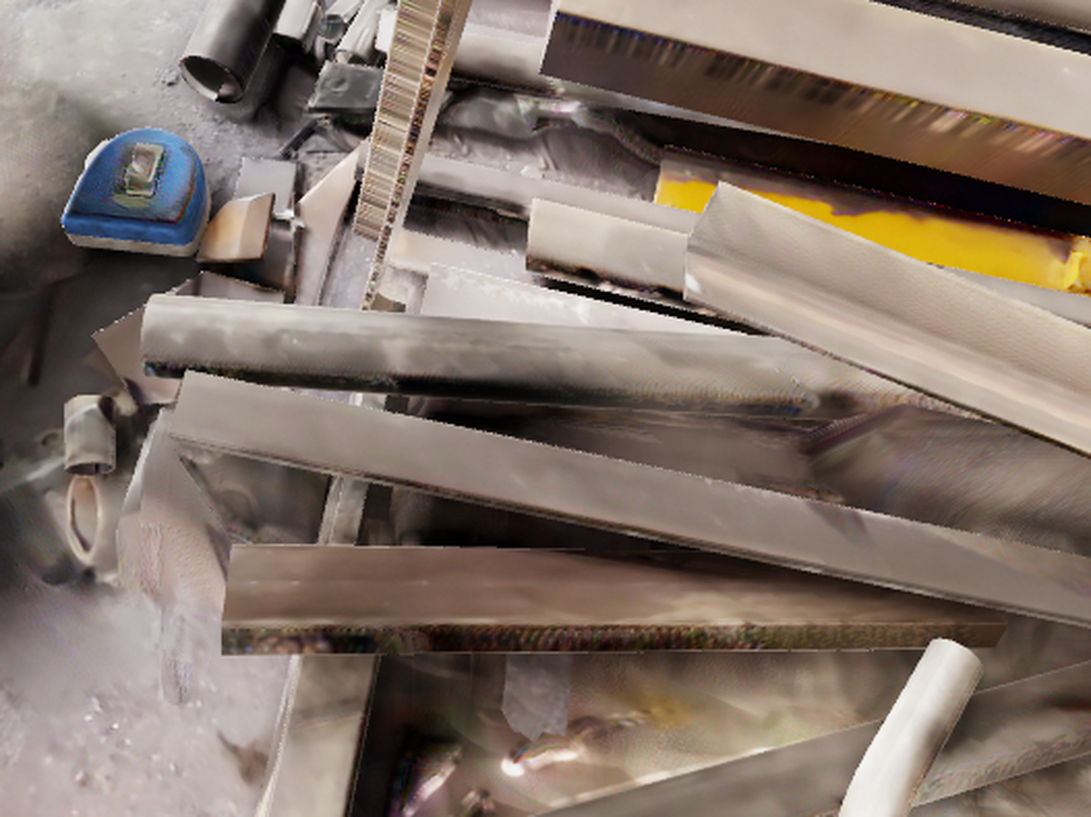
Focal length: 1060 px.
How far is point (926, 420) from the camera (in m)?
0.416
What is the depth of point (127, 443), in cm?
48.9
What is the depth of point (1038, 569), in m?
0.454
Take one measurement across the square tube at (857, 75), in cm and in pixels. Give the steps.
True size ≈ 7.5 cm
Opposite edges: (841, 146), (875, 2)
Apparent size = sqrt((875 - 841)^2 + (146 - 2)^2) = 148 px
